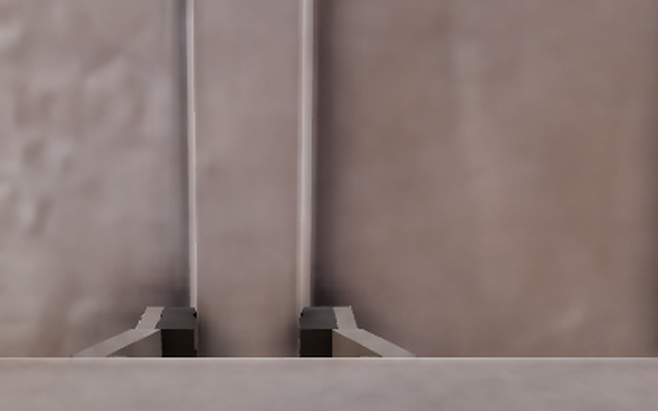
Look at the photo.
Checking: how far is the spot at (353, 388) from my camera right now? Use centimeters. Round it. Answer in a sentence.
Seen from the camera, the spot at (353, 388) lies at a depth of 12 cm.
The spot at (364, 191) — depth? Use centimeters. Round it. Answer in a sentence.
The estimated depth of the spot at (364, 191) from the camera is 18 cm.
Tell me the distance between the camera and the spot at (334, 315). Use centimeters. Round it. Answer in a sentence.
The range from the camera to the spot at (334, 315) is 17 cm.
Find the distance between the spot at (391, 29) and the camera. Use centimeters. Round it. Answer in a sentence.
The camera sees the spot at (391, 29) at a depth of 17 cm.
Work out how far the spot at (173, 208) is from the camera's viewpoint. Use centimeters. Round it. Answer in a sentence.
The distance between the lens and the spot at (173, 208) is 18 cm.
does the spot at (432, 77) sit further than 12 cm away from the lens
yes
